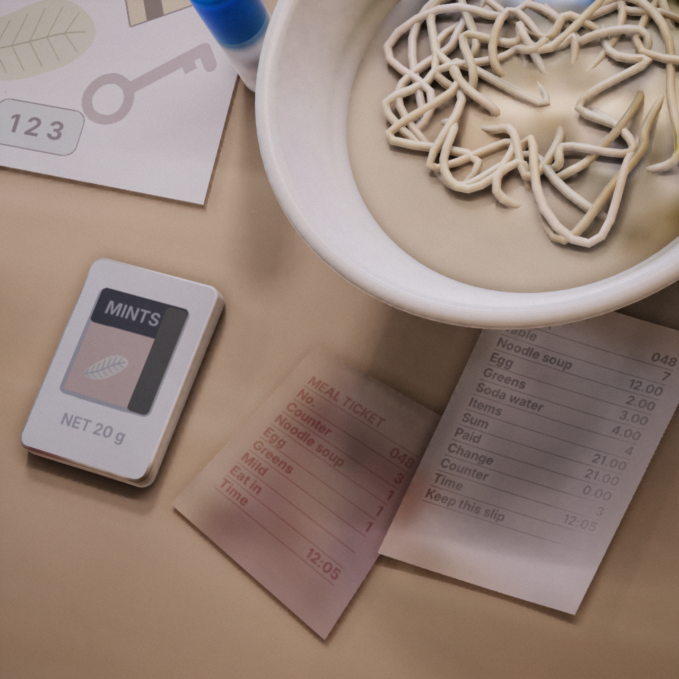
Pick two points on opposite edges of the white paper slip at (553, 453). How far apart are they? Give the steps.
Physical span: about 8.2 cm
Endpoints: (447, 404), (635, 492)
Span in pixels = sqrt((635 - 447)^2 + (492 - 404)^2) = 208 px
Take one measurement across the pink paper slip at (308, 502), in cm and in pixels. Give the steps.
Physical span: about 9.4 cm
Endpoints: (247, 572), (404, 395)
Span in pixels = sqrt((404 - 247)^2 + (572 - 395)^2) = 237 px
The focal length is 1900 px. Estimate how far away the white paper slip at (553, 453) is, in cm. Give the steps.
Distance from the camera = focal length * physical span / span in pixels = 1900 * 8.2 / 208 = 74.9 cm
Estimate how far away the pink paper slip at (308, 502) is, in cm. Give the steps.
Distance from the camera = focal length * physical span / span in pixels = 1900 * 9.4 / 237 = 75.4 cm
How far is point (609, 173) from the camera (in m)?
0.70
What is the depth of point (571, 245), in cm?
69.9
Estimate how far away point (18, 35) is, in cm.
87.9
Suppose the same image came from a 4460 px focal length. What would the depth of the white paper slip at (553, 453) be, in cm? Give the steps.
Distance from the camera = focal length * physical span / span in pixels = 4460 * 8.2 / 208 = 175.8 cm
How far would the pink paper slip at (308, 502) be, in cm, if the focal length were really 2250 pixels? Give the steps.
Distance from the camera = focal length * physical span / span in pixels = 2250 * 9.4 / 237 = 89.2 cm
